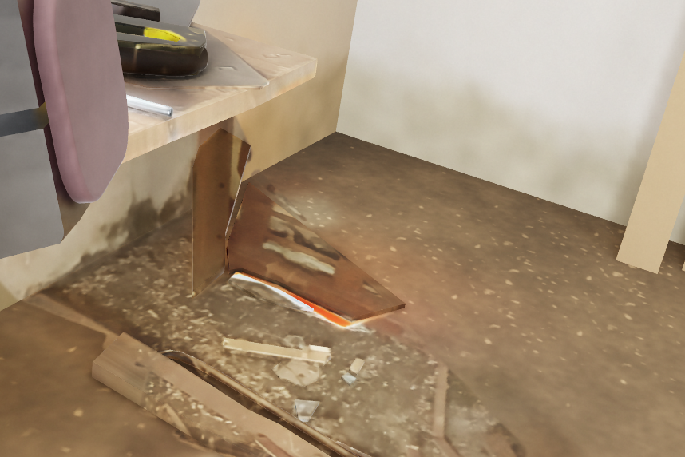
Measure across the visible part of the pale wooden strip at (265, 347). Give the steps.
Actual span ≈ 23.1 cm
Edge pixels: (223, 342), (330, 357)
Span in pixels = sqrt((330 - 223)^2 + (357 - 342)^2) = 108 px
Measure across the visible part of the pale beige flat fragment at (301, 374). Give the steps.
Actual span ≈ 10.0 cm
Edge pixels: (271, 370), (318, 377)
Span in pixels = sqrt((318 - 271)^2 + (377 - 370)^2) = 48 px
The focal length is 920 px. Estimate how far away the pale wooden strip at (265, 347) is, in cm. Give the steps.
Depth = focal length * actual span / span in pixels = 920 * 23.1 / 108 = 196.8 cm
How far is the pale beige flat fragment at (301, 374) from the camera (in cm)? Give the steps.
Depth = focal length * actual span / span in pixels = 920 * 10.0 / 48 = 191.7 cm
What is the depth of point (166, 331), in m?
2.008
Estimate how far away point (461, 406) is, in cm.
198.0
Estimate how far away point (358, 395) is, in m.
1.941
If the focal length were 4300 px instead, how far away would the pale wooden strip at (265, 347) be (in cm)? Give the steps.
Depth = focal length * actual span / span in pixels = 4300 * 23.1 / 108 = 919.7 cm
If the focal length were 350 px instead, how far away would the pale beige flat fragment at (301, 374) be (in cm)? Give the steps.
Depth = focal length * actual span / span in pixels = 350 * 10.0 / 48 = 72.9 cm
